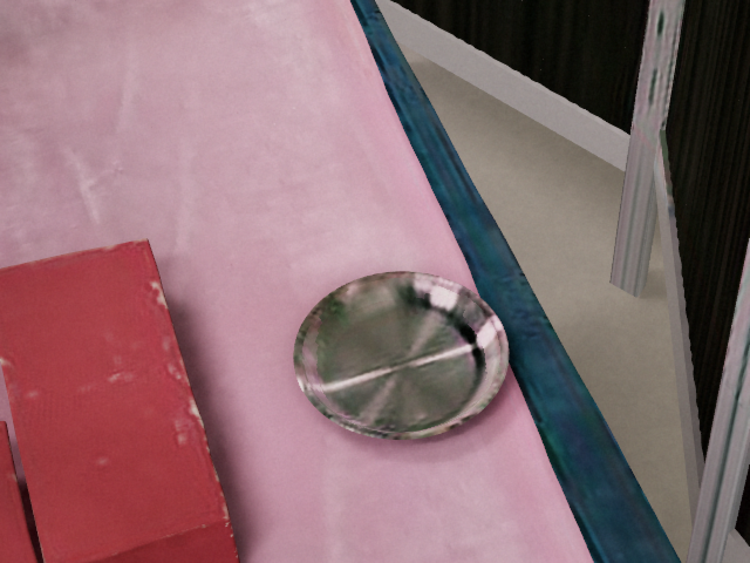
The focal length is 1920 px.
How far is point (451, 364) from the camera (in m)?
1.258
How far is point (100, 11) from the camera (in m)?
1.500
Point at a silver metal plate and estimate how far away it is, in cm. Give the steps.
Pixel: (436, 358)
Edges: (292, 355), (508, 355)
Size in pixels = 508 - 292 = 216 px
Real size: about 14.0 cm
Depth = focal length * real size / size in pixels = 1920 * 14.0 / 216 = 124.4 cm
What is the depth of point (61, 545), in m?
1.109
